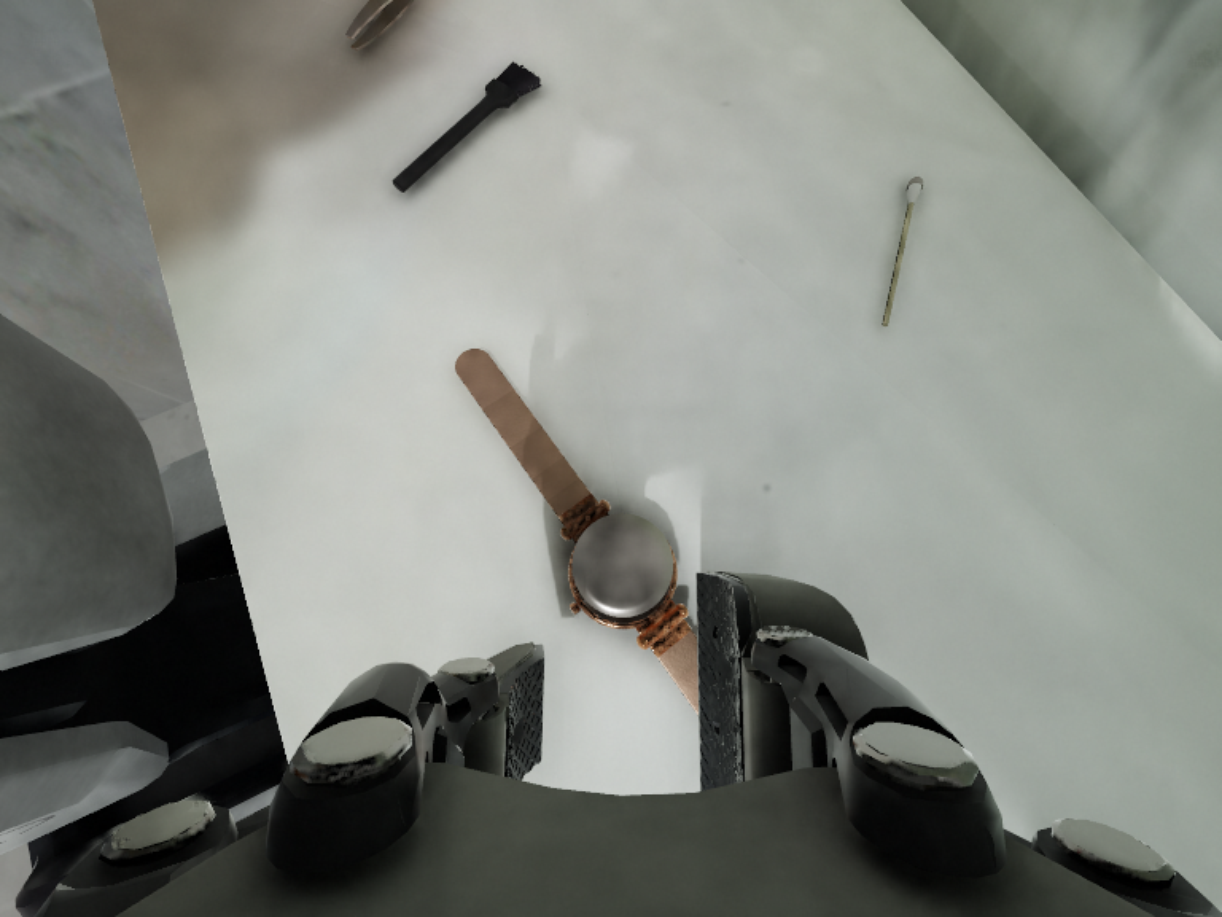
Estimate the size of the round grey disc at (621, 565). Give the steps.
Real size: about 3.0 cm
Edges: (599, 611), (645, 519)
Size in pixels = sqrt((645 - 599)^2 + (611 - 519)^2) = 103 px
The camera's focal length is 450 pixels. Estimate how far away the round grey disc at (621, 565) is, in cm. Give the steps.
Distance from the camera = focal length * real size / size in pixels = 450 * 3.0 / 103 = 13.1 cm
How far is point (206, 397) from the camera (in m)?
0.156
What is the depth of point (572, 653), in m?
0.135
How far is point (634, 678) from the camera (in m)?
0.133
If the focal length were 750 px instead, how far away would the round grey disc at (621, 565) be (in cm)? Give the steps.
Distance from the camera = focal length * real size / size in pixels = 750 * 3.0 / 103 = 21.8 cm
